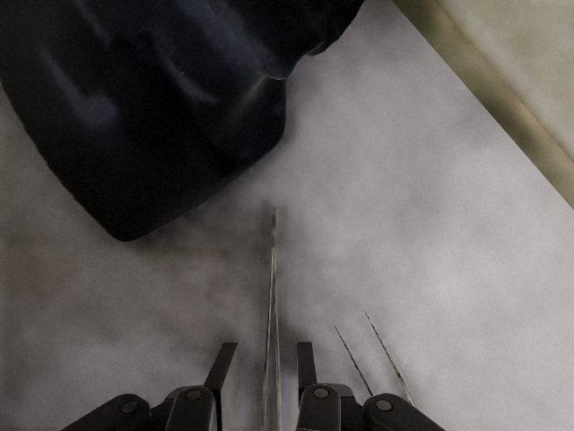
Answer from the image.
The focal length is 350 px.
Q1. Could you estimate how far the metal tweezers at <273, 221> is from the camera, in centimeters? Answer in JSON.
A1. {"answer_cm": 14.6}

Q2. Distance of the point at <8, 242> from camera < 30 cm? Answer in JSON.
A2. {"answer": true}

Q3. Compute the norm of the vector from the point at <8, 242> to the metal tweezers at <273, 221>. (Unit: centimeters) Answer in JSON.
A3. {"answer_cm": 12.2}

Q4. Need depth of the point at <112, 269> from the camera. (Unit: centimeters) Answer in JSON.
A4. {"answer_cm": 15.7}

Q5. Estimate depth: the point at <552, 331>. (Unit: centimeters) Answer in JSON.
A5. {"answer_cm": 15.5}

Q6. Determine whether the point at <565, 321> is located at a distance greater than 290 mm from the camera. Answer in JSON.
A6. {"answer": false}

